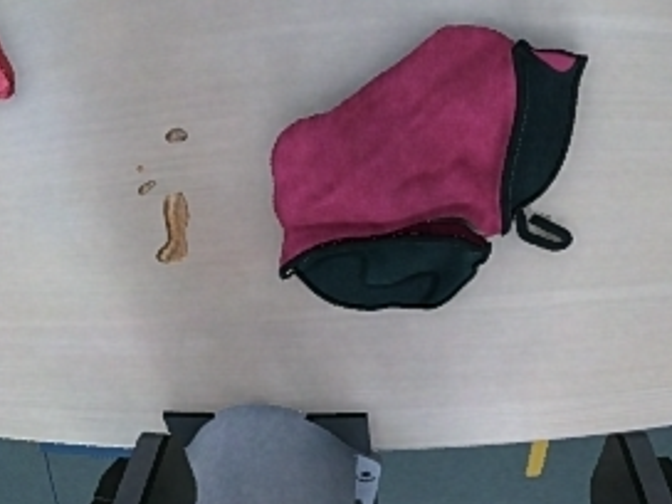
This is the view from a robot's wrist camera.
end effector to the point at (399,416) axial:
9.2 in
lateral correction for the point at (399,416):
right 0.2 in
